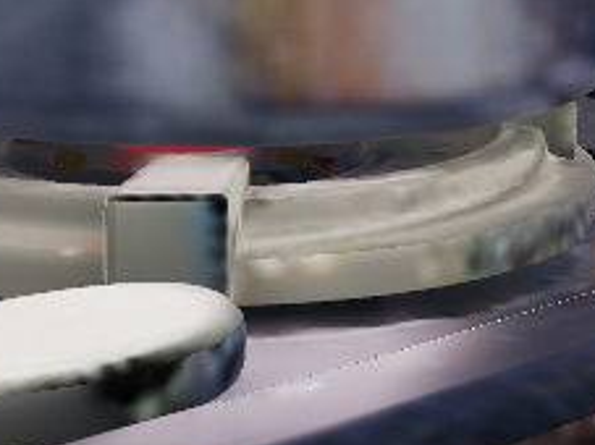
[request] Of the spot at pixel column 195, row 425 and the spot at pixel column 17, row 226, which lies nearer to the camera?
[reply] spot at pixel column 195, row 425
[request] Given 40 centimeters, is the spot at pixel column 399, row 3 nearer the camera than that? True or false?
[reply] true
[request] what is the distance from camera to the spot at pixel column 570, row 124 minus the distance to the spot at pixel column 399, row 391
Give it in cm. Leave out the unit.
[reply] 6.1
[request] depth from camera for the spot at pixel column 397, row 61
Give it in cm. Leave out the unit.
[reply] 18.0
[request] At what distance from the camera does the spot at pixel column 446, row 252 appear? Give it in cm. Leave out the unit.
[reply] 17.9
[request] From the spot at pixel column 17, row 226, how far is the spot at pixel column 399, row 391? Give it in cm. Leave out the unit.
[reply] 4.5
